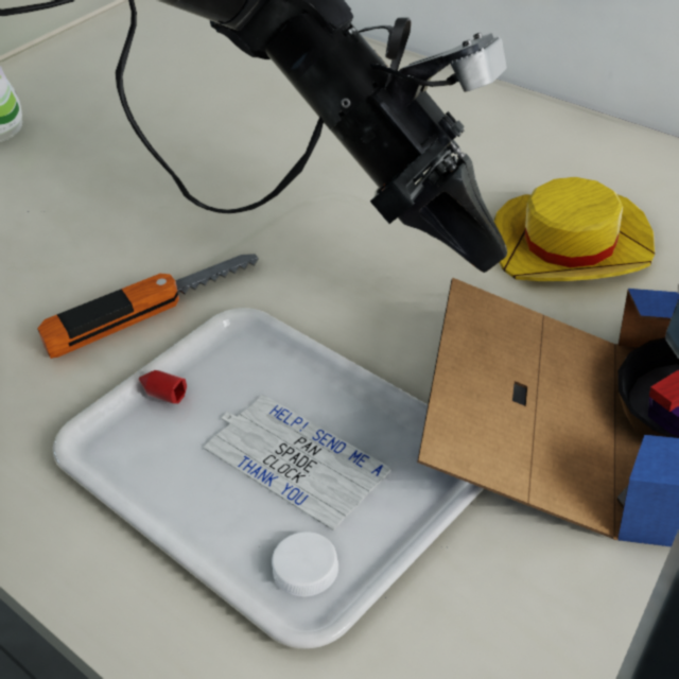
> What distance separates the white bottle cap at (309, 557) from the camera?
approximately 0.609 meters
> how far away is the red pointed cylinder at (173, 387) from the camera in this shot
approximately 0.714 meters
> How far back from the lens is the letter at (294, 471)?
approximately 0.670 meters
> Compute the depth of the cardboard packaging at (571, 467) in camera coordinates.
approximately 0.646 meters
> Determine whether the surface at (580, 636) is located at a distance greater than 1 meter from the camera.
no
